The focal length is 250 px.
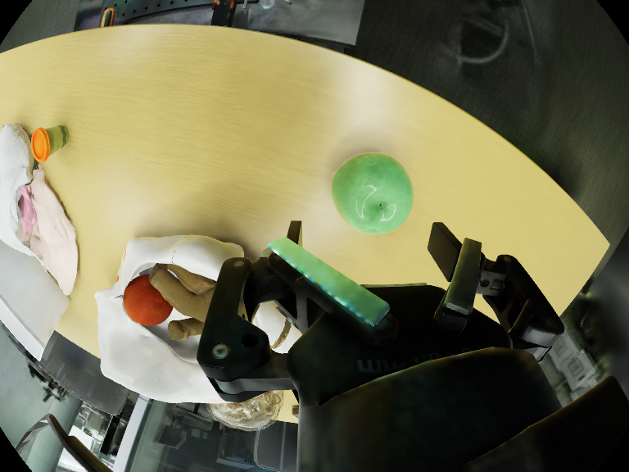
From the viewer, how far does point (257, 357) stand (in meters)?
0.069

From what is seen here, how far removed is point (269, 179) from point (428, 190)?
0.188m

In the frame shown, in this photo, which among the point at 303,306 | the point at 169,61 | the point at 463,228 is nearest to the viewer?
the point at 303,306

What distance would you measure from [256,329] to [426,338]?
0.183 ft

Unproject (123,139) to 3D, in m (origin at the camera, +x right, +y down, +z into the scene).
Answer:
(-0.248, -0.125, 0.246)

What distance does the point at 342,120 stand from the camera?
243mm

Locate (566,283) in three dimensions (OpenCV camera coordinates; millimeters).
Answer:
(576, 110, 367)

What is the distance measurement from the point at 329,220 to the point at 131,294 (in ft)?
0.928

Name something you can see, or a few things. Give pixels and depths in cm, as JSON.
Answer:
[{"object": "pink cloth", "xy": [29, 211], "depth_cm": 24.6}, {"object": "green apple", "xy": [382, 191], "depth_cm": 20.5}]

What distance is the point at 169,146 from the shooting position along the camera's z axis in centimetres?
25.5

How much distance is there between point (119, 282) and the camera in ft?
1.036

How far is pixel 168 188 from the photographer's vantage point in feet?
0.927

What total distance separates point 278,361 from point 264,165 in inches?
9.14

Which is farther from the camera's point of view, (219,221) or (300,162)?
(219,221)

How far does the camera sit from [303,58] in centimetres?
21.1

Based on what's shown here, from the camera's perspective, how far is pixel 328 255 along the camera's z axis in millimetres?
329

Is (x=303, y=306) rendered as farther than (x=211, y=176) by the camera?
No

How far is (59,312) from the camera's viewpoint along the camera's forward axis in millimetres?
369
